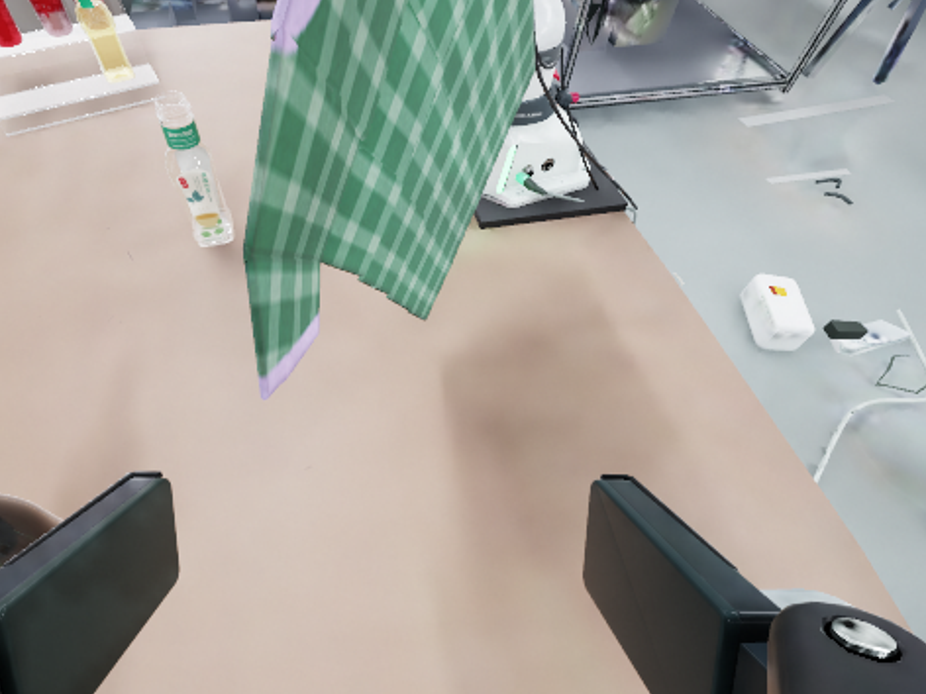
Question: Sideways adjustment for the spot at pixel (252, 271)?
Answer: The left/right displacement of the spot at pixel (252, 271) relative to the tool tip is 62 millimeters to the left.

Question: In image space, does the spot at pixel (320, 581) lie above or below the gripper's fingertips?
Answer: In the image, the spot at pixel (320, 581) is below the gripper's fingertips.

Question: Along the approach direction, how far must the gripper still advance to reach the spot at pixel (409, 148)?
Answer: The forward distance from the fingertips along the approach axis to the spot at pixel (409, 148) is 305 millimeters.

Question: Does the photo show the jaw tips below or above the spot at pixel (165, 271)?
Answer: In the photo, the jaw tips are below the spot at pixel (165, 271).

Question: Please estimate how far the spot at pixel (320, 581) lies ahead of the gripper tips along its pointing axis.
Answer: For the fingertips to be even with the spot at pixel (320, 581), the arm must advance 345 millimeters.

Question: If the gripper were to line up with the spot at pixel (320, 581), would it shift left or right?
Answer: With respect to the fingers, the spot at pixel (320, 581) is located on the left.

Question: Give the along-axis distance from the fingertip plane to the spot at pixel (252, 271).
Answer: Depth-wise, along the approach, the spot at pixel (252, 271) lies in front of the fingers by 132 millimeters.

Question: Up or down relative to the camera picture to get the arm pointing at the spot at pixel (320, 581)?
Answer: Pointing the TCP at the spot at pixel (320, 581) means moving it in the image down.

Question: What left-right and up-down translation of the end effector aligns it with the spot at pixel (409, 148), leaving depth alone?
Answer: To aim the arm at the spot at pixel (409, 148), jog it 9 millimeters to the right and 132 millimeters up.

